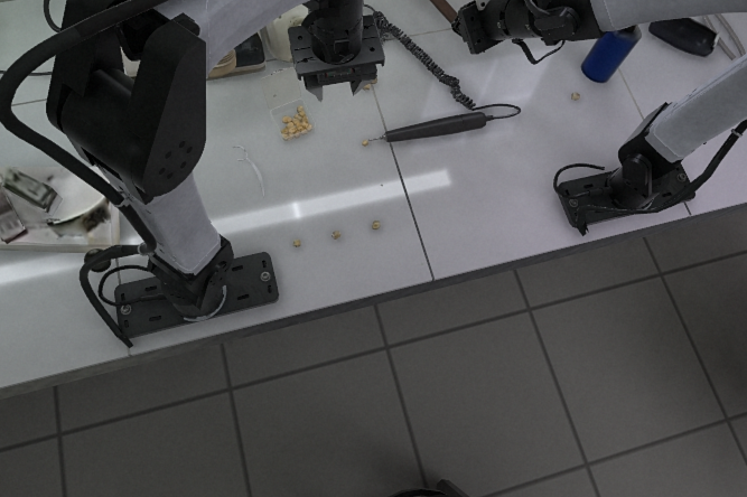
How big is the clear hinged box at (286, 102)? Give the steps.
Real span ≈ 10.0 cm
Endpoints: (274, 72), (300, 138)
Span in the image = √((300 - 274)² + (138 - 72)²) = 71 px
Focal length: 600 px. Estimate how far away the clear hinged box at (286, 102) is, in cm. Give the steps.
Distance from the camera = focal length · real span / span in the image = 600 · 10.0 / 71 = 84.5 cm
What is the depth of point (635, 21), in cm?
63.9
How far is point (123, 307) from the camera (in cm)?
74.6
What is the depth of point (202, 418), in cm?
143.9
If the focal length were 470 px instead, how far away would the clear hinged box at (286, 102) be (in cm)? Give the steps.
Distance from the camera = focal length · real span / span in the image = 470 · 10.0 / 71 = 66.2 cm
